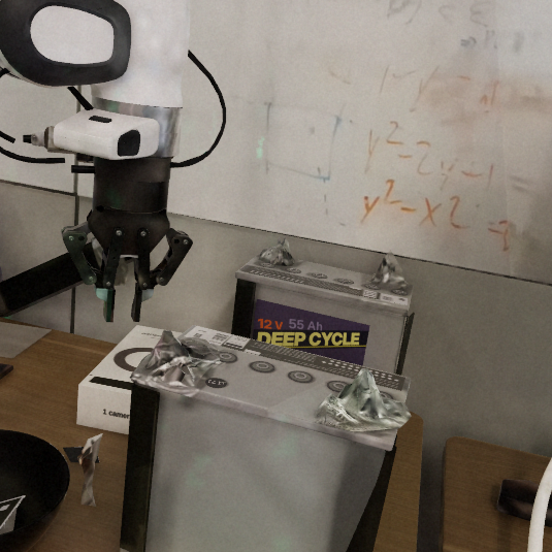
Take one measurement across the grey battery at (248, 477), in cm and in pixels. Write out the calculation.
Real size ≈ 22.2 cm
Opposite edges: (128, 445), (381, 513)
Size in the image = √((381 − 128)² + (513 − 445)²) = 262 px
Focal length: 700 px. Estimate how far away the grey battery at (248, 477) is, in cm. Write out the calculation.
Distance from the camera = focal length × real size / size in the image = 700 × 22.2 / 262 = 59.3 cm
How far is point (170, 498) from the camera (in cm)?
61.7
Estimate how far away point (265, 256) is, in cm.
99.3
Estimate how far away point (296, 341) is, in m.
0.923
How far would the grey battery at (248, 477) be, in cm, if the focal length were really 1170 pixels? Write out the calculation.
Distance from the camera = focal length × real size / size in the image = 1170 × 22.2 / 262 = 99.1 cm
